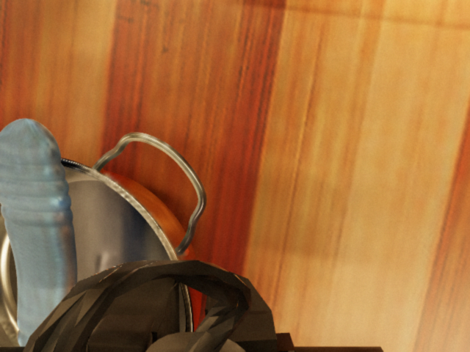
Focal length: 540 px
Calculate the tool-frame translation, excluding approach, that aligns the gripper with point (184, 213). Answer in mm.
left: 5 millimeters, up: 26 millimeters
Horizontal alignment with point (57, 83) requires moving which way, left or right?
left
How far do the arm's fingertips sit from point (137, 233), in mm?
36 millimeters
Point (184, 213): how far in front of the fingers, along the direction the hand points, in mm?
19 millimeters
